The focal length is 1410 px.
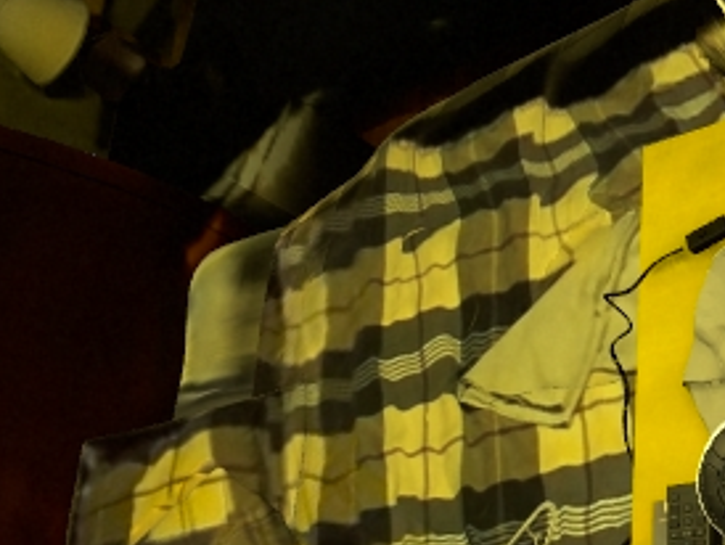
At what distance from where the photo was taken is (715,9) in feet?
6.659

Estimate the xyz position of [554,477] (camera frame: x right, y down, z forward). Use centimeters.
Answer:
(27.7, 29.6, 203.7)

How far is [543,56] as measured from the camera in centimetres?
232.5

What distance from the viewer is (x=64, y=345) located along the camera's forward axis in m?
2.692

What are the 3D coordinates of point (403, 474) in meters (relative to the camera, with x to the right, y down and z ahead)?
(0.065, 0.319, 2.229)

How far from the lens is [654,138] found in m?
2.078

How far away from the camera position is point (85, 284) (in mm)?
2761

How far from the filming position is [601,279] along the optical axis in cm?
207.8

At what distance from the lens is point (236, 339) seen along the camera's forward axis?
2724 millimetres

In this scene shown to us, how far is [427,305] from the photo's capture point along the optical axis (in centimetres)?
233.0

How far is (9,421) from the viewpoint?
8.473ft

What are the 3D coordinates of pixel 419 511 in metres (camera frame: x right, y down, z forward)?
(0.088, 0.369, 2.176)
